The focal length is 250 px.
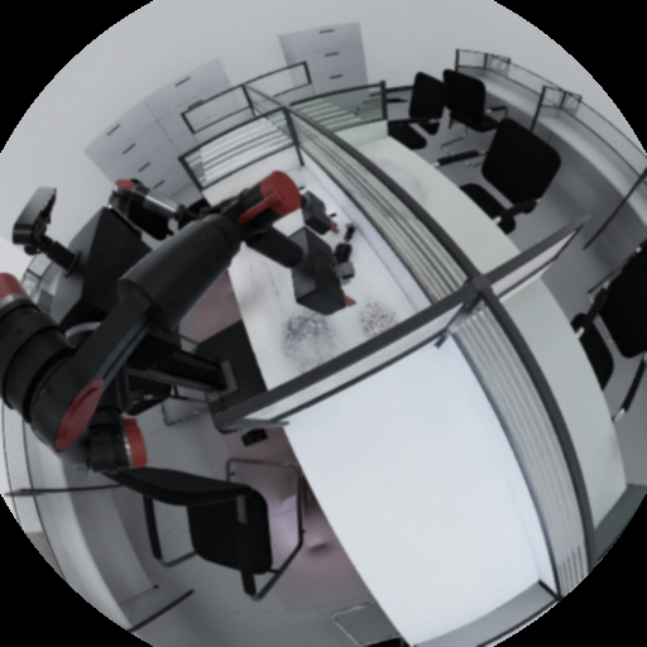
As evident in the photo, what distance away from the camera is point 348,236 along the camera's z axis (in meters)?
0.861

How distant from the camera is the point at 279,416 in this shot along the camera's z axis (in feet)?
1.812

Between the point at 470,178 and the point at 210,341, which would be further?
the point at 470,178

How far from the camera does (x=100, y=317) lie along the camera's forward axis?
33.5 centimetres

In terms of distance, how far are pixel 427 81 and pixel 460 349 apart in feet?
6.296

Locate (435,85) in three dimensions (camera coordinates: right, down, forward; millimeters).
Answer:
(767, -1635, 1047)

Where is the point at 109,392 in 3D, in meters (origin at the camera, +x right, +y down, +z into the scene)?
(-0.366, 0.118, 0.309)

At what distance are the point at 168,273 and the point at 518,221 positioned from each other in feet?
7.926

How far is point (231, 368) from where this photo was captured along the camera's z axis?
1254 millimetres

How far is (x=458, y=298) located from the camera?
36.5cm

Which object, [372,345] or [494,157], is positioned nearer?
[372,345]

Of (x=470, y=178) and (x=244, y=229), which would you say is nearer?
(x=244, y=229)

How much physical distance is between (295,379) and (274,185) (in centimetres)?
26.6

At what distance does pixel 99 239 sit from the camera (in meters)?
0.358

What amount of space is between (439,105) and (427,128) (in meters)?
0.241

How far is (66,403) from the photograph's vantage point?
0.075 metres

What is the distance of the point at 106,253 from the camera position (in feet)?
1.233

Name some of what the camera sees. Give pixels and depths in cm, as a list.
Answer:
- black computer mouse (341, 258): 80.2 cm
